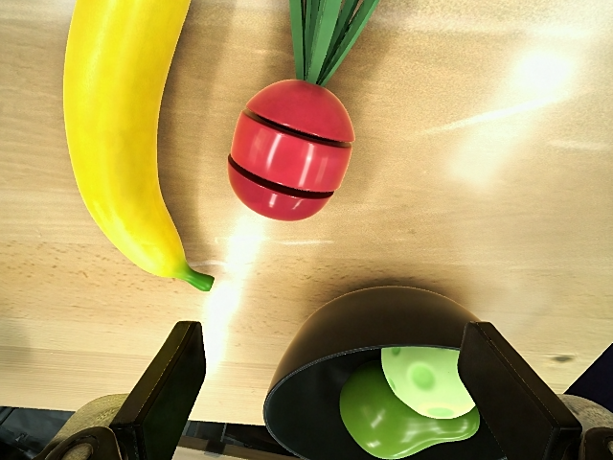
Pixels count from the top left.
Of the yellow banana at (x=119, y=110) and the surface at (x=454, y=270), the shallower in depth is the yellow banana at (x=119, y=110).
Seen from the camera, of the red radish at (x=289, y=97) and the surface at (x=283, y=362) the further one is the surface at (x=283, y=362).
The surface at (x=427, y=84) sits 141 mm from the camera.
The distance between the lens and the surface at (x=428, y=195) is 173 mm.
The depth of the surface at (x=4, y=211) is 196 mm.
